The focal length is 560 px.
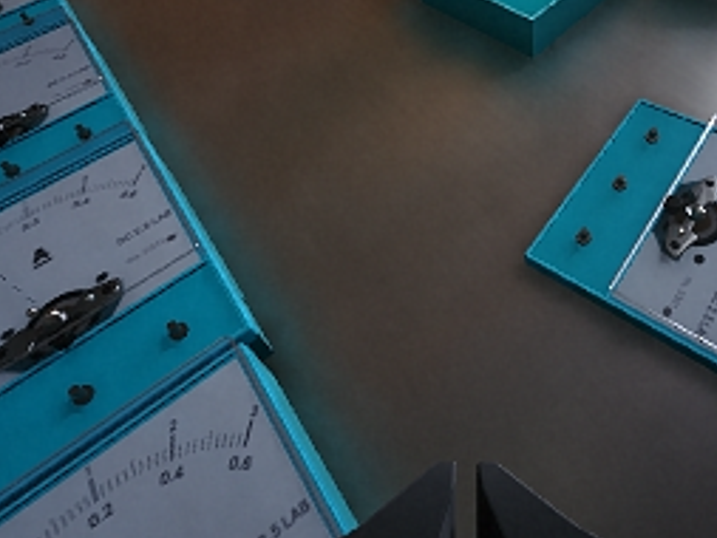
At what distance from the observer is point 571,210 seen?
0.200 metres

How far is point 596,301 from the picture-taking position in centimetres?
18.3

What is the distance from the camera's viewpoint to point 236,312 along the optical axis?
189 mm

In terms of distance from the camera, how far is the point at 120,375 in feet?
0.623

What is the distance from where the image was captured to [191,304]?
19.6 centimetres

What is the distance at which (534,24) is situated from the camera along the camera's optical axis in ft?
0.752

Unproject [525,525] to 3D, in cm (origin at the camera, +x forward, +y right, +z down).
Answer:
(5.1, 1.5, 2.1)

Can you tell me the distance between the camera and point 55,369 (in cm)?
19.7

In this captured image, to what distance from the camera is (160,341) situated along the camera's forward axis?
0.192m

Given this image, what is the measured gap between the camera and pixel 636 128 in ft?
0.685
